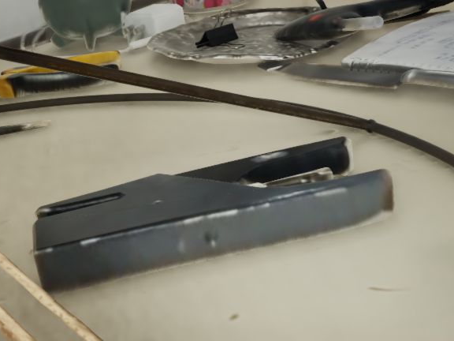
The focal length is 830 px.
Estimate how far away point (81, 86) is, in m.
0.662
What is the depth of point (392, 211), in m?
0.382
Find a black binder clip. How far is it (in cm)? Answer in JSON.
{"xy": [230, 32], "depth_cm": 71.9}
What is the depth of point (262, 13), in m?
0.781
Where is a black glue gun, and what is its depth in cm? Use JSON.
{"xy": [347, 17], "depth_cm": 62.6}
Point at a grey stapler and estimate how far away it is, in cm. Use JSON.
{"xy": [100, 232], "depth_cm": 35.3}
